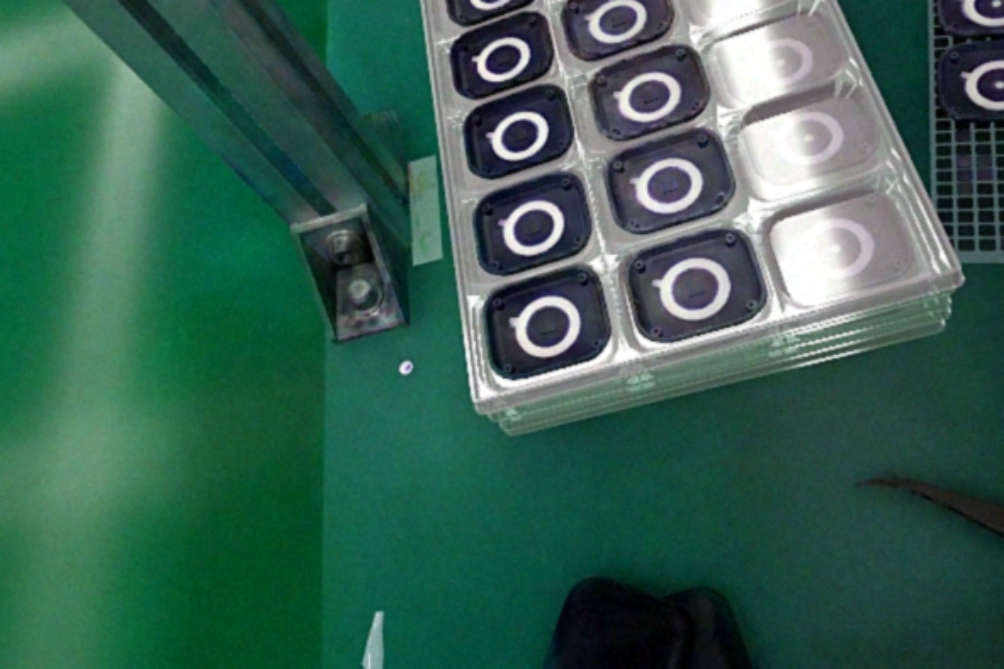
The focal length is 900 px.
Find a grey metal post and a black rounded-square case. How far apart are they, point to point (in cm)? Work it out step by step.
Grey metal post: pixel (191, 43), depth ≈ 28.9 cm
Black rounded-square case: pixel (571, 325), depth ≈ 31.1 cm
Offset across the image ≈ 15.3 cm
Depth offset = 31.1 - 28.9 = 2.2 cm
Straight-line distance = sqrt(offset across the image^2 + depth offset^2) = sqrt(15.3^2 + 2.2^2) = 15.5 cm
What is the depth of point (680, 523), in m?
0.312
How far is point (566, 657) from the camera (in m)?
0.295
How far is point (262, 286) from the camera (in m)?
0.430
